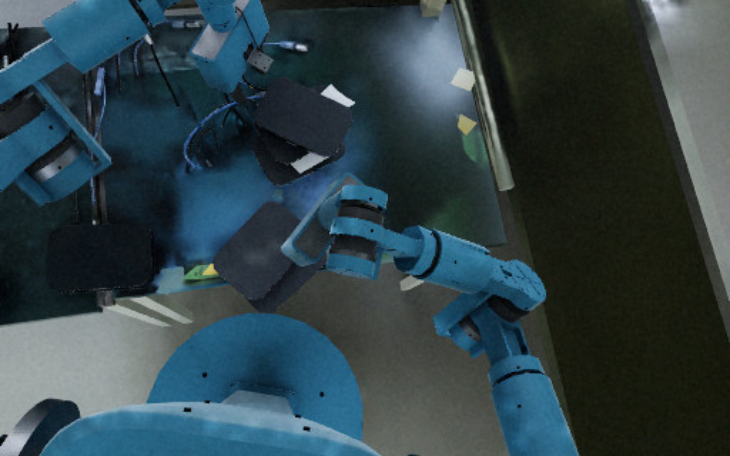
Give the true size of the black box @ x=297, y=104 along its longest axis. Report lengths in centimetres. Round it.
16
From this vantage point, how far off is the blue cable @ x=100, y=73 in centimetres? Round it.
103
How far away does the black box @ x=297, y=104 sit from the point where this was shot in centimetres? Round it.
99
